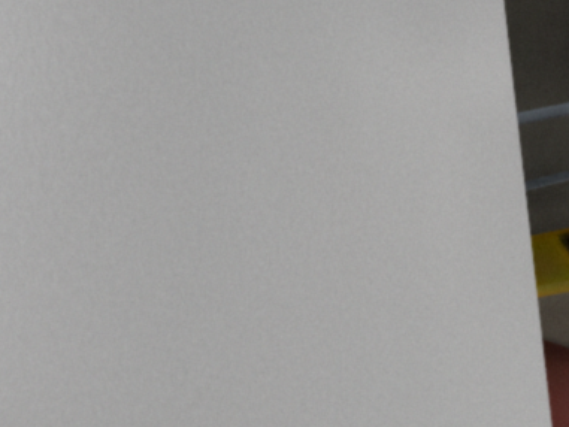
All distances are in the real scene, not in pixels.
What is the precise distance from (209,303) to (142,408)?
4.7cm

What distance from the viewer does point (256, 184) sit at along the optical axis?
43.3 cm

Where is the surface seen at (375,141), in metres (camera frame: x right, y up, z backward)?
(0.034, 0.027, -0.508)

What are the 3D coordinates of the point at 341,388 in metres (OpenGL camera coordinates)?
(0.019, -0.059, -0.452)

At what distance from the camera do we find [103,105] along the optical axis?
0.38 m

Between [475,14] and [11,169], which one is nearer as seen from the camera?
[11,169]

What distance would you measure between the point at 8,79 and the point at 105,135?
3.8 centimetres

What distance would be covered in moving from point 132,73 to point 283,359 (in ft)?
0.34

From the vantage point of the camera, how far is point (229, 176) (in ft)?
1.38

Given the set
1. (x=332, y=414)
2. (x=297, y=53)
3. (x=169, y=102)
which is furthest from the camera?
(x=297, y=53)

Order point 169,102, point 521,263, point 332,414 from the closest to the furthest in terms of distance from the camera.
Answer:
1. point 169,102
2. point 332,414
3. point 521,263

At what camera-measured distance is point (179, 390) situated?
37.8cm

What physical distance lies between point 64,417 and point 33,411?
0.01 m

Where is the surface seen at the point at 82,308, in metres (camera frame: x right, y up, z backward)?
(-0.053, -0.025, -0.350)

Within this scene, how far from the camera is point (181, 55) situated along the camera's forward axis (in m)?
0.41

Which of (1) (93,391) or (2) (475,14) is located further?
(2) (475,14)

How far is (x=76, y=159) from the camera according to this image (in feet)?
1.18

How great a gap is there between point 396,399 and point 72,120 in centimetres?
18.0

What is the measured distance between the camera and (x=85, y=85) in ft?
1.22

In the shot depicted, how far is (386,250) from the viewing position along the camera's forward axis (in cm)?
49.8

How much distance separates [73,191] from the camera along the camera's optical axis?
35.7 cm

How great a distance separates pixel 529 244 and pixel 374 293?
0.15m

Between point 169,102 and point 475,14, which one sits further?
point 475,14
